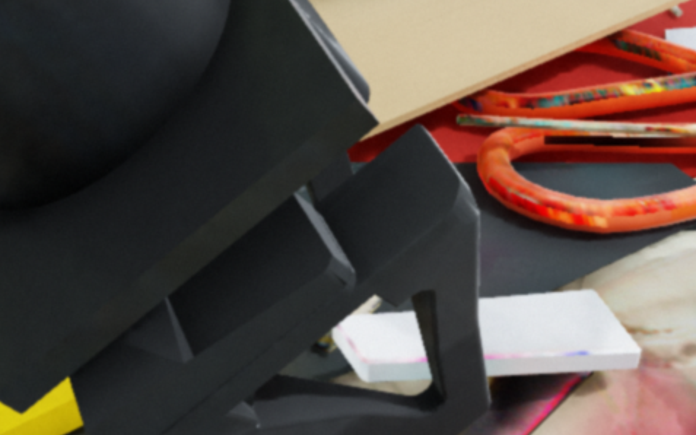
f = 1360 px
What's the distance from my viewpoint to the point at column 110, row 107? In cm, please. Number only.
19.9

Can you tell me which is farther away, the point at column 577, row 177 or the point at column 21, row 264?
point at column 577, row 177

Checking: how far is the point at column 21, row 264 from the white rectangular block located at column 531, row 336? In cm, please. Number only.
14.3

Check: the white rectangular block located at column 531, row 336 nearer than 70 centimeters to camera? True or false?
true

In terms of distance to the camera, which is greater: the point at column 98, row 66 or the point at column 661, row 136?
point at column 661, row 136

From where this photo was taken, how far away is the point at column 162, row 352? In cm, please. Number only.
20.6

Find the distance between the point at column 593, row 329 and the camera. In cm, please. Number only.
32.4

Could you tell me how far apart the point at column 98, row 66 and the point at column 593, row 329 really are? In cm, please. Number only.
16.7

